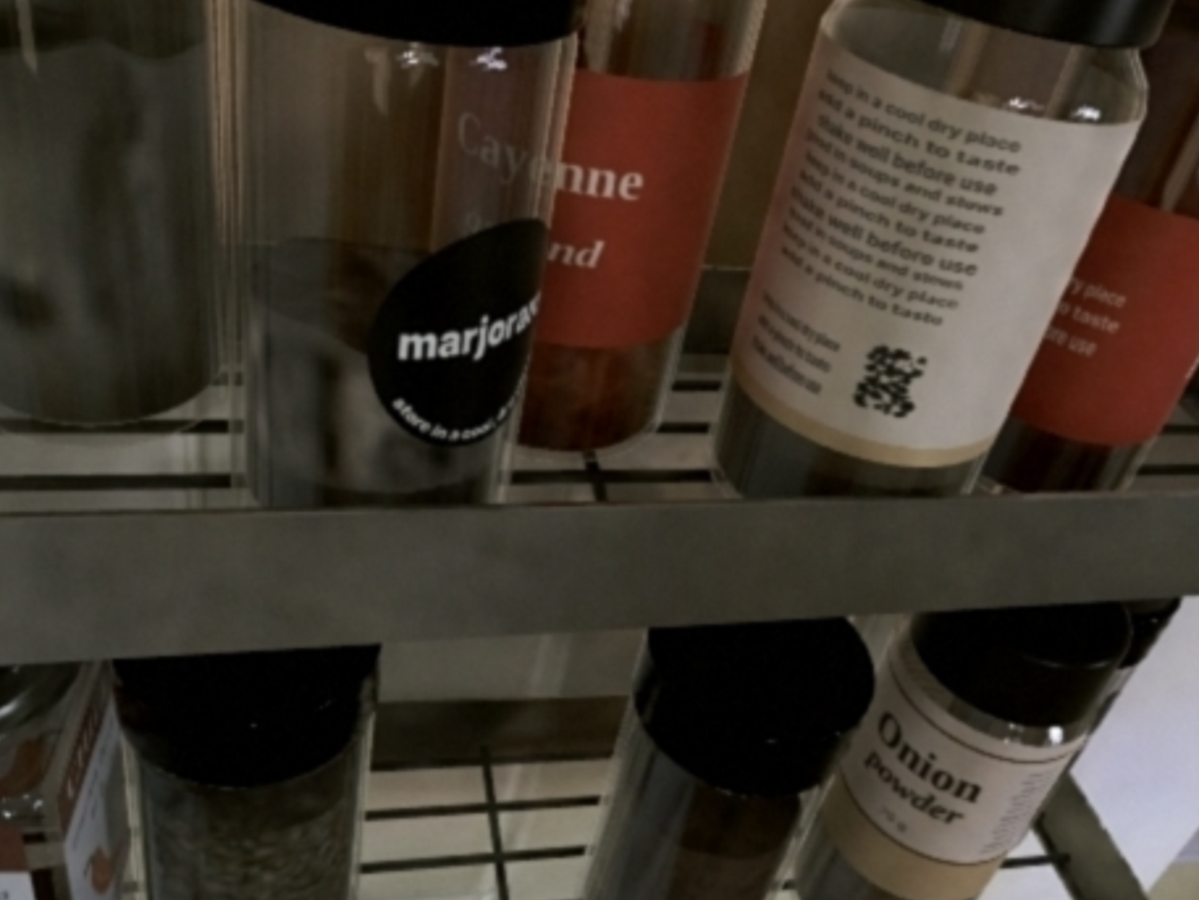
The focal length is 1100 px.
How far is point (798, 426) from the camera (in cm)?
16.8
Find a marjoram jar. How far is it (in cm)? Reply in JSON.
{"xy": [363, 232], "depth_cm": 12.3}
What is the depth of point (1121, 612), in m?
0.218
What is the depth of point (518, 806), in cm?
27.8
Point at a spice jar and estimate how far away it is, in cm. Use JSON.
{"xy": [940, 271], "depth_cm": 14.8}
